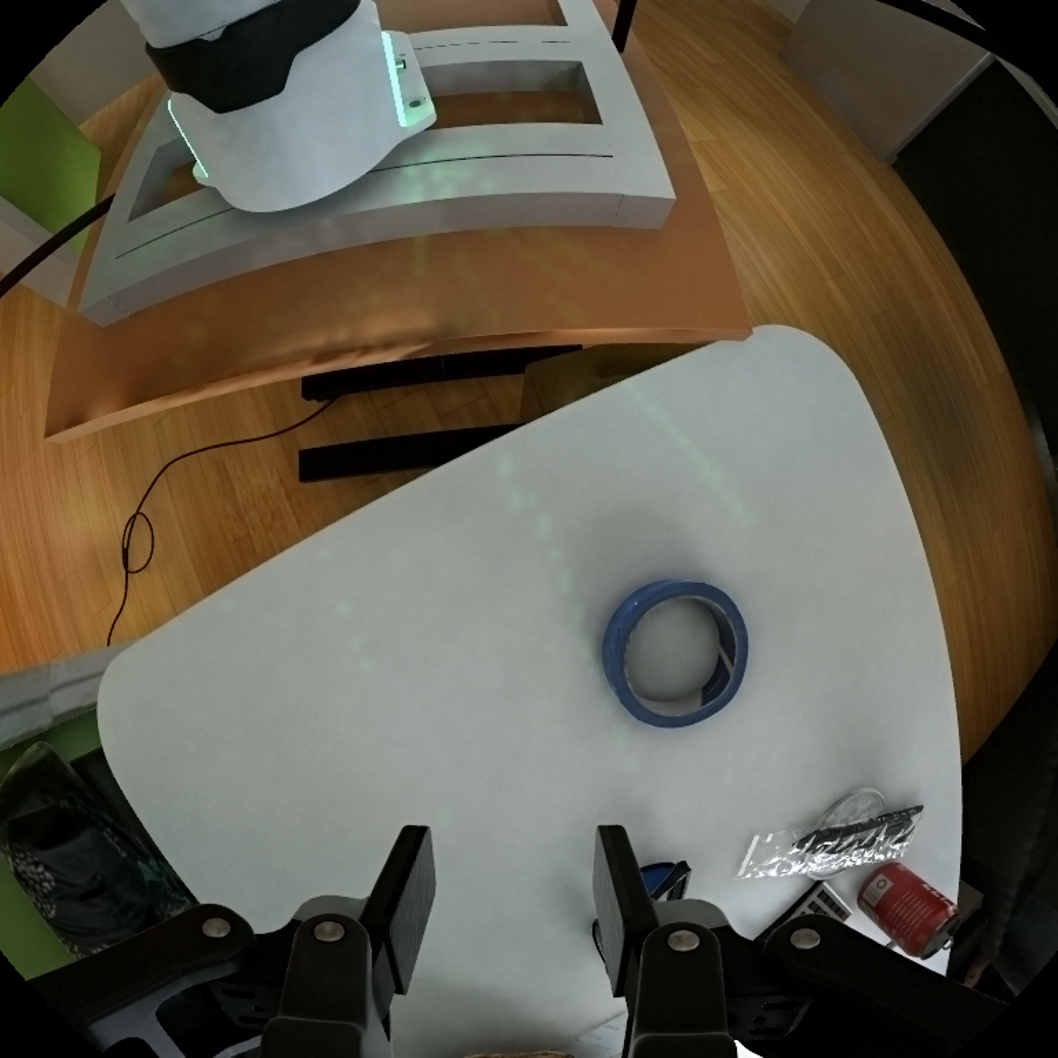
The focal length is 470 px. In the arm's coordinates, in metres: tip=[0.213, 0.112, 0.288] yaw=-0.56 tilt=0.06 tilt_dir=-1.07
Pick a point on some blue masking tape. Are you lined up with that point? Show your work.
Blue masking tape: pixel (668, 717)
Spot straight below the gripper: (507, 659)
Gap right in the picture ≈ 0.101 m
Gap up in the picture ≈ -0.036 m
Picture right, in the arm's axes = (cos(yaw), sin(yaw)) = (cos(-0.56), sin(-0.56)) = (0.847, -0.531)
Picture up, in the arm's axes = (-sin(yaw), cos(yaw)) = (0.531, 0.847)
Move = gap right · picture right + gap up · picture up = 0.101 · (0.847, -0.531) + (-0.036) · (0.531, 0.847) = (0.066, -0.084) m
Goal = tip + move = (0.213, 0.112) + (0.066, -0.084) = (0.279, 0.028) m
Length of the move = √(0.066² + (-0.084)²) = 0.107 m
Lined up (within 0.02 m)? 0.107 ≥ 0.02, so no
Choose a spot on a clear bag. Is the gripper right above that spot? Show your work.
Clear bag: pixel (755, 864)
Spot straight below the gripper: (507, 659)
Gap right in the picture ≈ 0.201 m
Gap up in the picture ≈ -0.196 m
Picture right, in the arm's axes = (cos(yaw), sin(yaw)) = (cos(-0.56), sin(-0.56)) = (0.847, -0.531)
Picture up, in the arm's axes = (-sin(yaw), cos(yaw)) = (0.531, 0.847)
Move = gap right · picture right + gap up · picture up = 0.201 · (0.847, -0.531) + (-0.196) · (0.531, 0.847) = (0.066, -0.273) m
Goal = tip + move = (0.213, 0.112) + (0.066, -0.273) = (0.279, -0.161) m
Length of the move = √(0.066² + (-0.273)²) = 0.281 m
Lined up (within 0.02 m)? 0.281 ≥ 0.02, so no
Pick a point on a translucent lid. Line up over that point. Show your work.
Translucent lid: pixel (836, 812)
Spot straight below the gripper: (507, 659)
Gap right in the picture ≈ 0.288 m
Gap up in the picture ≈ -0.169 m
Picture right, in the arm's axes = (cos(yaw), sin(yaw)) = (cos(-0.56), sin(-0.56)) = (0.847, -0.531)
Picture up, in the arm's axes = (-sin(yaw), cos(yaw)) = (0.531, 0.847)
Move = gap right · picture right + gap up · picture up = 0.288 · (0.847, -0.531) + (-0.169) · (0.531, 0.847) = (0.154, -0.296) m
Goal = tip + move = (0.213, 0.112) + (0.154, -0.296) = (0.367, -0.184) m
Length of the move = √(0.154² + (-0.296)²) = 0.334 m
Lined up before moving (within 0.02 m)? 0.334 ≥ 0.02, so no
